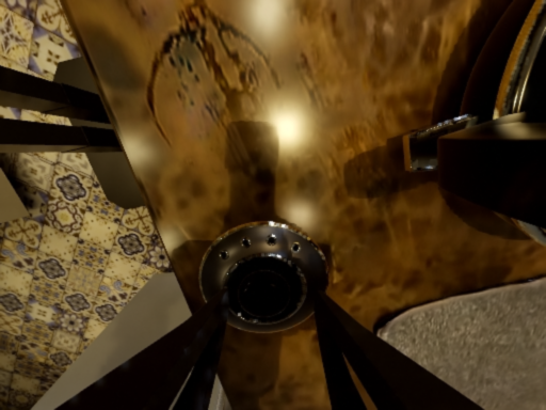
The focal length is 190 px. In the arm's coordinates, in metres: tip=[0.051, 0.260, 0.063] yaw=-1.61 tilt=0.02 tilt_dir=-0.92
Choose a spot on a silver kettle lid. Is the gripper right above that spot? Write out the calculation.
Silver kettle lid: at (285, 257)
Spot straight below the gripper: (271, 278)
Gap right in the image ~ 0.007 m
Gap up in the image ~ 0.021 m
Image right, in the arm's axes = (cos(yaw), sin(yaw)) = (cos(-1.61), sin(-1.61)) = (-0.039, -0.999)
Image up, in the arm's axes = (-sin(yaw), cos(yaw)) = (0.999, -0.039)
Move = gap right * image right + gap up * image up = 0.007 * (-0.039, -0.999) + 0.021 * (0.999, -0.039) = (0.021, -0.008) m
Goal = tip + move = (0.051, 0.260) + (0.021, -0.008) = (0.072, 0.252) m
Distance to move = sqrt(0.021**2 + (-0.008)**2) = 0.022 m
Lined up (within 0.02 m)? 0.022 >= 0.02, so no
